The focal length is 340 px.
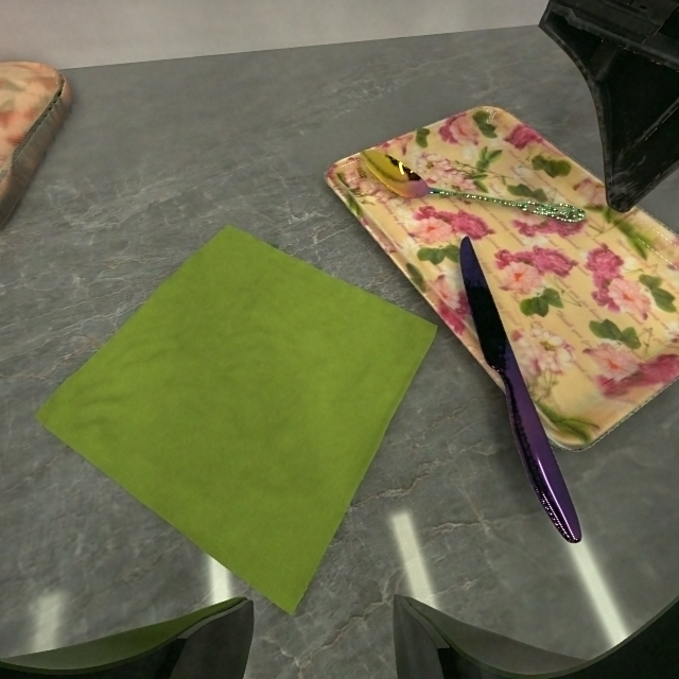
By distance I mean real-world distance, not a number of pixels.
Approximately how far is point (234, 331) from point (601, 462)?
0.26m

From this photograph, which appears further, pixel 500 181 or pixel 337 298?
pixel 500 181

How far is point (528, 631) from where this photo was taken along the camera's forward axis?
18.0 cm

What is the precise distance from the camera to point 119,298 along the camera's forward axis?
0.27 meters

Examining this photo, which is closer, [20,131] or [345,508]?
[345,508]

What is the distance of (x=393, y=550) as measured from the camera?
0.641ft

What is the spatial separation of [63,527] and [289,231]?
0.838 ft

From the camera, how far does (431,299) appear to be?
25.1cm

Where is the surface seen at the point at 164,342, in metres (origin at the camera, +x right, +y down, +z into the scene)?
(-0.126, 0.002, 0.248)

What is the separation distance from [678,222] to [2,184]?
602 mm

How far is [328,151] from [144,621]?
15.42 inches

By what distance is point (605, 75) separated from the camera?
17.1 centimetres

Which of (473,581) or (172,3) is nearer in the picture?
(473,581)

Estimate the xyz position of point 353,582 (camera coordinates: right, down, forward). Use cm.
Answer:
(0.8, 13.3, 18.8)

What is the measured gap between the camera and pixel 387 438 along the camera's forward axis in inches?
8.79

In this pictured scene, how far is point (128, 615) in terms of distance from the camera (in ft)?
0.59

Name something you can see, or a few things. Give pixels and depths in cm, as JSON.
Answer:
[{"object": "green napkin", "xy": [294, 422], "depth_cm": 22.5}, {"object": "spoon", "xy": [389, 170], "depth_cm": 31.7}, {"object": "dark purple knife", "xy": [491, 347], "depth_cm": 23.2}]

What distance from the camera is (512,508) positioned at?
0.21 metres
